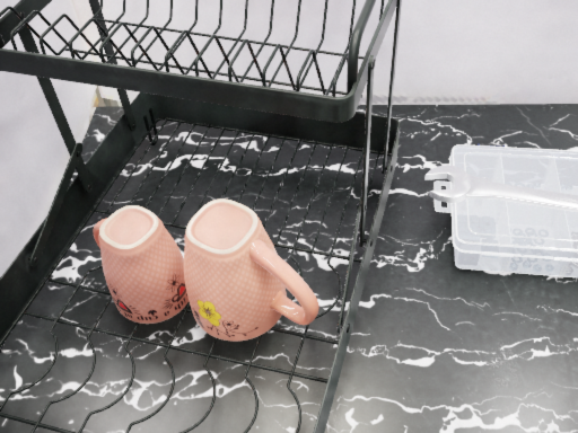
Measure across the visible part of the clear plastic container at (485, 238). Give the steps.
Actual span ≈ 6.6 cm
Edge pixels: (503, 272), (509, 201)
Span in pixels = √((509 - 503)² + (272 - 201)²) = 71 px
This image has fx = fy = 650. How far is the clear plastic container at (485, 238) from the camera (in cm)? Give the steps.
Distance from the camera = focal length · actual span / span in pixels = 650 · 6.6 / 71 = 60.4 cm
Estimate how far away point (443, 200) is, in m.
0.60
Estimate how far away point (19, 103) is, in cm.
62.8
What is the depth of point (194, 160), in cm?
72.9
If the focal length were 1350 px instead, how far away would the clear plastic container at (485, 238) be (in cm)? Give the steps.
Distance from the camera = focal length · actual span / span in pixels = 1350 · 6.6 / 71 = 125.5 cm
